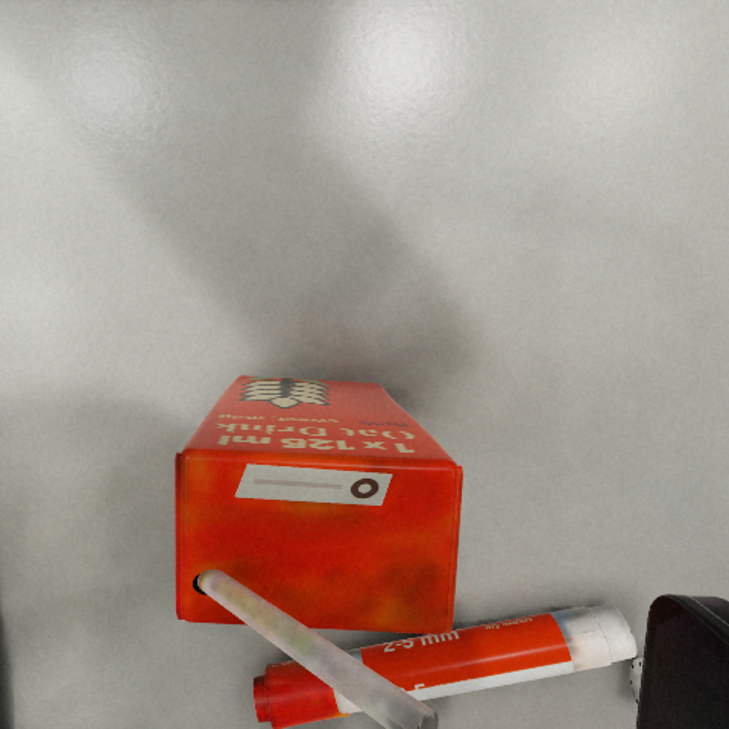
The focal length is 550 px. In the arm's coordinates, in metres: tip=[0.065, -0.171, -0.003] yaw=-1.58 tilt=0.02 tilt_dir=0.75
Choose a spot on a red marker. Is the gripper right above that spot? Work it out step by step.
Red marker: at (609, 637)
Going straight down, the gripper lands at: (305, 528)
Error right in the image ≈ 0.093 m
Error up in the image ≈ -0.067 m
Image right, in the arm's axes = (cos(yaw), sin(yaw)) = (cos(-1.58), sin(-1.58)) = (-0.009, -1.000)
Image up, in the arm's axes = (-sin(yaw), cos(yaw)) = (1.000, -0.009)
Move = error right × image right + error up × image up = 0.093 × (-0.009, -1.000) + (-0.067) × (1.000, -0.009) = (-0.068, -0.092) m
New position = tip + move = (0.065, -0.171) + (-0.068, -0.092) = (-0.003, -0.263) m
Distance to move = √((-0.068)² + (-0.092)²) = 0.114 m
Lined up (within 0.02 m)? 0.114 ≥ 0.02, so no
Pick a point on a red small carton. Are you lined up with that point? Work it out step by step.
Red small carton: at (351, 489)
Going straight down, the gripper lands at: (305, 528)
Error right in the image ≈ 0.008 m
Error up in the image ≈ 0.007 m
Image right, in the arm's axes = (cos(yaw), sin(yaw)) = (cos(-1.58), sin(-1.58)) = (-0.009, -1.000)
Image up, in the arm's axes = (-sin(yaw), cos(yaw)) = (1.000, -0.009)
Move = error right × image right + error up × image up = 0.008 × (-0.009, -1.000) + 0.007 × (1.000, -0.009) = (0.007, -0.008) m
New position = tip + move = (0.065, -0.171) + (0.007, -0.008) = (0.072, -0.179) m
Distance to move = √(0.007² + (-0.008)²) = 0.011 m
Lined up (within 0.02 m)? 0.011 < 0.02, so yes
